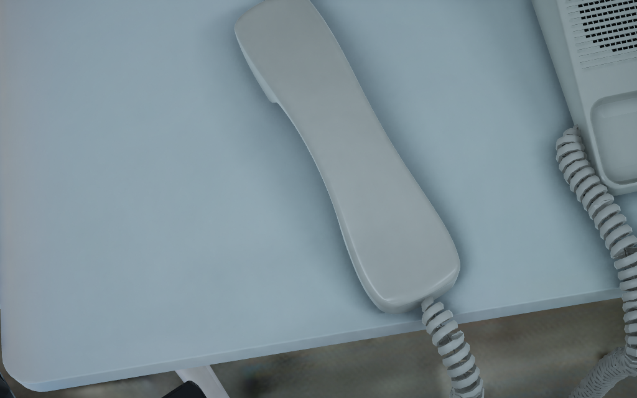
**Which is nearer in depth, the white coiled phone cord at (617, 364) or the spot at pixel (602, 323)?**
The white coiled phone cord at (617, 364).

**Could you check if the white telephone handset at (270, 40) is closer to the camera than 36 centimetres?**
No.

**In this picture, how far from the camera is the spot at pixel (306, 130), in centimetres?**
58.0 centimetres.

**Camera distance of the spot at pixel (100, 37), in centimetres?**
65.7 centimetres.

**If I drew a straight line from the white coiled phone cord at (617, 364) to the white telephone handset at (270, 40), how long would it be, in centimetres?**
27.1 centimetres.

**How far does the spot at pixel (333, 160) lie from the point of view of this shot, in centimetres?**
57.4 centimetres.

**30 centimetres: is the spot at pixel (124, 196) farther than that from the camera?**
Yes.

